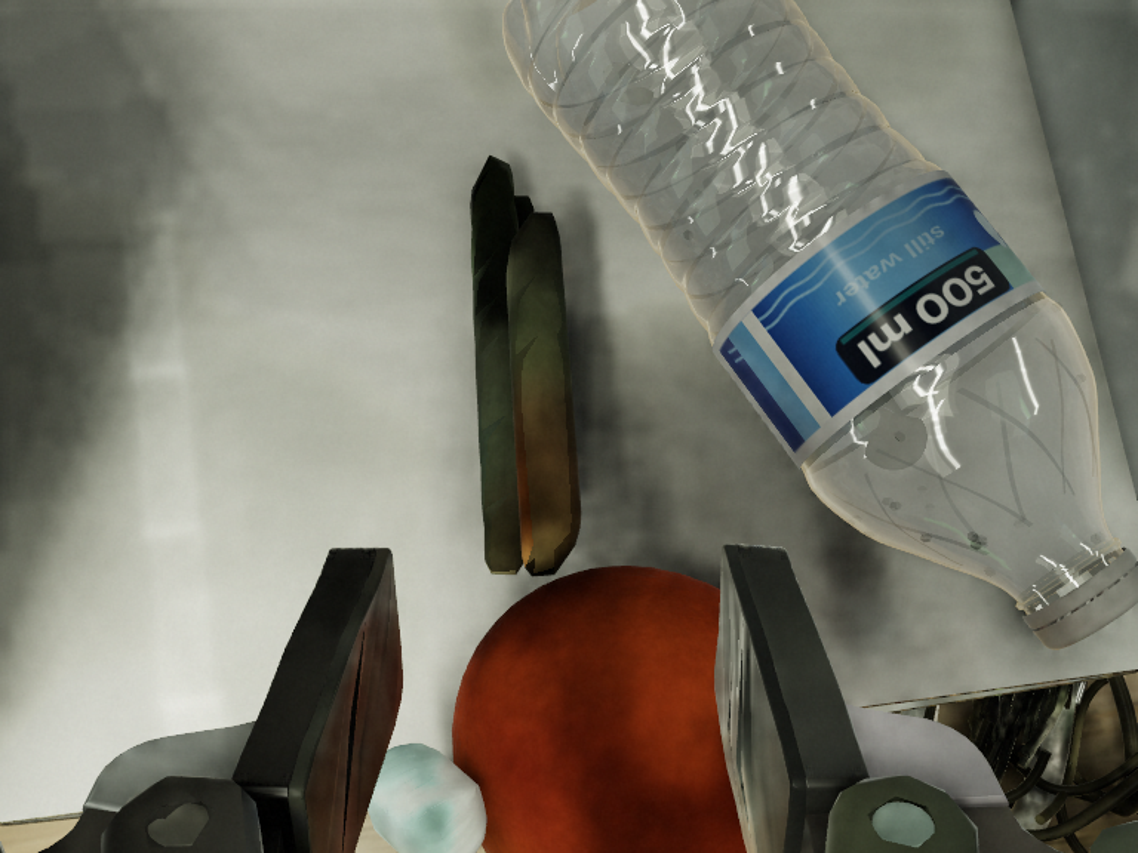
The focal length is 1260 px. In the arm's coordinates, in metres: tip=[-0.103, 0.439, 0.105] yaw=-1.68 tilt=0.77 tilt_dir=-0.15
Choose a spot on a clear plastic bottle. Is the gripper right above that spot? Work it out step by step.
Clear plastic bottle: at (848, 368)
Spot straight below the gripper: (545, 668)
Offset right in the image ≈ 0.061 m
Offset up in the image ≈ 0.060 m
Image right, in the arm's axes = (cos(yaw), sin(yaw)) = (cos(-1.68), sin(-1.68)) = (-0.109, -0.994)
Image up, in the arm's axes = (-sin(yaw), cos(yaw)) = (0.994, -0.109)
Move = offset right × image right + offset up × image up = 0.061 × (-0.109, -0.994) + 0.060 × (0.994, -0.109) = (0.053, -0.067) m
New position = tip + move = (-0.103, 0.439) + (0.053, -0.067) = (-0.050, 0.372) m
Distance to move = √(0.053² + (-0.067)²) = 0.085 m
Lined up (within 0.02 m)? 0.085 ≥ 0.02, so no
